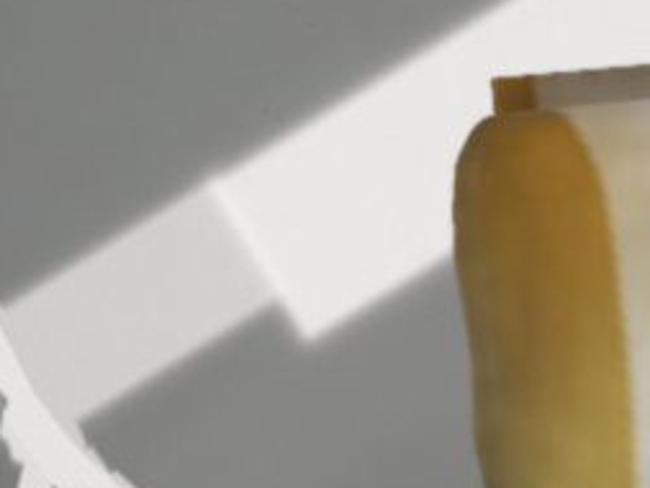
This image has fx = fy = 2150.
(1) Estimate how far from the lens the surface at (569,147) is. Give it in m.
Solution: Maybe 0.217 meters.
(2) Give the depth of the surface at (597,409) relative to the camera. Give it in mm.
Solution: Close to 212 millimeters.
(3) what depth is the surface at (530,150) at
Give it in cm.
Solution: Close to 22.0 centimeters.
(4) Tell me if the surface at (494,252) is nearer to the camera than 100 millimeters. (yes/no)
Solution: no
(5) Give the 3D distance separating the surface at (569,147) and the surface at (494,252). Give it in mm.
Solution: It's about 15 millimeters.
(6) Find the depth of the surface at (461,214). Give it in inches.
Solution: Looks like 9.3 inches.
